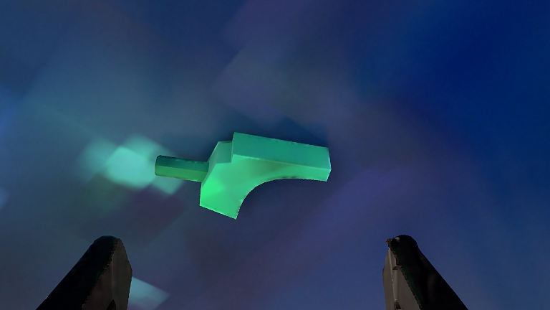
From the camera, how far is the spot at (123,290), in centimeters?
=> 11.9 centimeters
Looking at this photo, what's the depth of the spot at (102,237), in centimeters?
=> 11.6 centimeters
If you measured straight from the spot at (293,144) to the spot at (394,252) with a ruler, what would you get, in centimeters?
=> 4.1 centimeters
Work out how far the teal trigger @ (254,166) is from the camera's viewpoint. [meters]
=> 0.134 meters
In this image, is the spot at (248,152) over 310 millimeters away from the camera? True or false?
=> false
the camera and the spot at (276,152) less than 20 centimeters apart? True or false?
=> true
